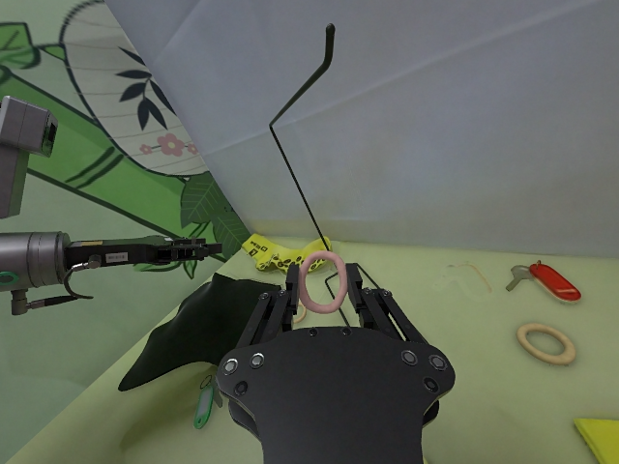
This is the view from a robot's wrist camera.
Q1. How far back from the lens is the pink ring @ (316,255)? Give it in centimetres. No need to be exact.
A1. Roughly 14 centimetres from the viewpoint.

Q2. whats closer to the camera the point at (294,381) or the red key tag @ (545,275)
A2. Pretty sure it's the point at (294,381).

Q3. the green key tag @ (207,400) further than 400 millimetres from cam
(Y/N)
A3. N.

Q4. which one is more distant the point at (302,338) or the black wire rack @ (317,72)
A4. The black wire rack @ (317,72) is further away.

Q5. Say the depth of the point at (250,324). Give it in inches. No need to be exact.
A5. The depth is 4 inches.

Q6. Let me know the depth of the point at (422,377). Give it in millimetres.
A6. About 71 millimetres.

